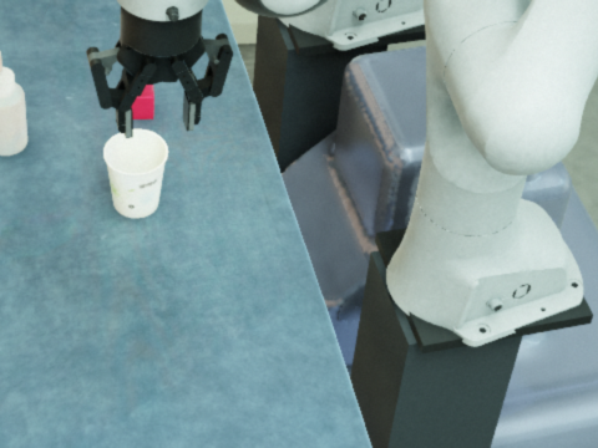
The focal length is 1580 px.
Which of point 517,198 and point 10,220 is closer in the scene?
point 517,198

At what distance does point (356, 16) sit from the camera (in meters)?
2.05

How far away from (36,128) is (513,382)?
741 mm

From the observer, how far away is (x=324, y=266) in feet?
6.81

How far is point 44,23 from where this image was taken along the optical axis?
2.06m

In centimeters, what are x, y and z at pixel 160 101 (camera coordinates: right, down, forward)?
(-17.4, -15.4, 198.1)

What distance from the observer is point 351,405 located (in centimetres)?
168.7

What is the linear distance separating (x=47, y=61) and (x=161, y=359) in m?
0.50

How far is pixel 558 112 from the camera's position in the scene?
1.46m

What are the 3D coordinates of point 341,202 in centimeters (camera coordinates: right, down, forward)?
(5.7, -2.9, 210.2)

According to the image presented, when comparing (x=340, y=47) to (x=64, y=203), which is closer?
(x=64, y=203)

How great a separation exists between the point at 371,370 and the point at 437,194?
345 mm

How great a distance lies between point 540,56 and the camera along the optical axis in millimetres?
1465

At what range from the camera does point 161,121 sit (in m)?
1.96

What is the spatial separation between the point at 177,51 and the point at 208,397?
41.9 cm

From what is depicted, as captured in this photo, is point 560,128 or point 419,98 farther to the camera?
point 419,98

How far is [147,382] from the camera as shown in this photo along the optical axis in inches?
66.38

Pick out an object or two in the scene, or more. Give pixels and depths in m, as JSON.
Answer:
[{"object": "white wash bottle", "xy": [6, 115], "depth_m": 1.847}, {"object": "white paper cup", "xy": [122, 153], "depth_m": 1.839}]
